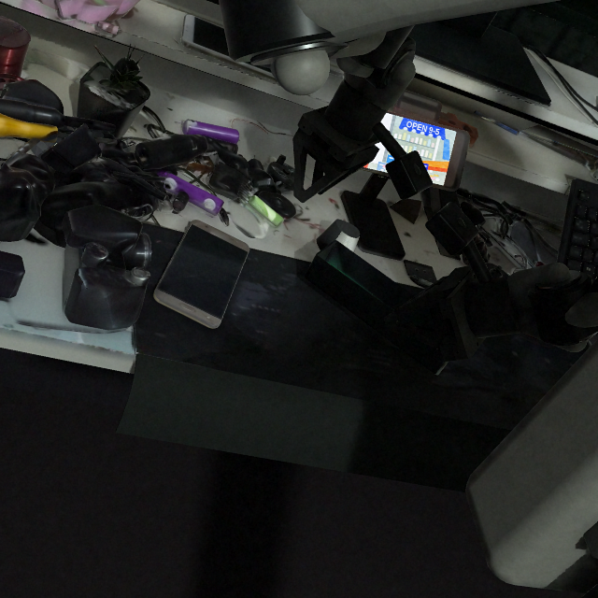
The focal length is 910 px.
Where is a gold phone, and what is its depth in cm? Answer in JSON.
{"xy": [203, 277], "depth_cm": 93.2}
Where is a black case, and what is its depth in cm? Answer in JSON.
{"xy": [372, 306], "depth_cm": 96.2}
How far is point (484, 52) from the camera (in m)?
1.147
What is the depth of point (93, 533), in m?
1.537
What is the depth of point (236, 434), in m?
0.866
